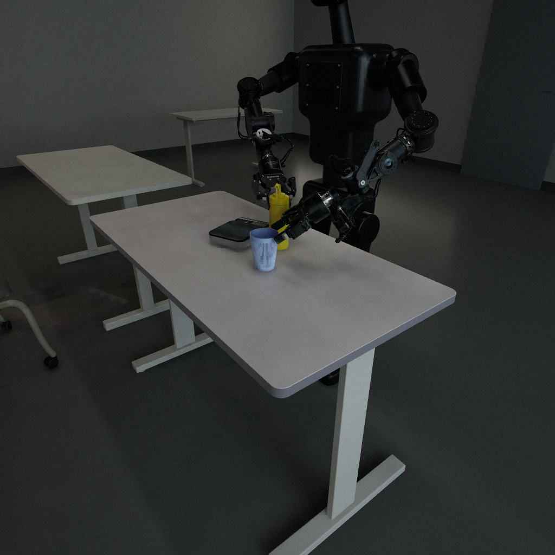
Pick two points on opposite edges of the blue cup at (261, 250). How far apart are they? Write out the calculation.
True size: about 12.6 cm
Edges: (259, 270), (264, 227)
Size in pixels = sqrt((264 - 259)^2 + (270 - 227)^2) = 43 px
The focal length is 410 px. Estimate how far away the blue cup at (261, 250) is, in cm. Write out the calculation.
Depth = focal length * true size / size in pixels = 410 * 12.6 / 43 = 120.1 cm
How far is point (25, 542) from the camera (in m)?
1.236
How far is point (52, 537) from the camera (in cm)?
124.8
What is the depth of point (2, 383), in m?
1.844
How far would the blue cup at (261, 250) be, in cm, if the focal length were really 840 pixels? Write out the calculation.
Depth = focal length * true size / size in pixels = 840 * 12.6 / 43 = 246.1 cm
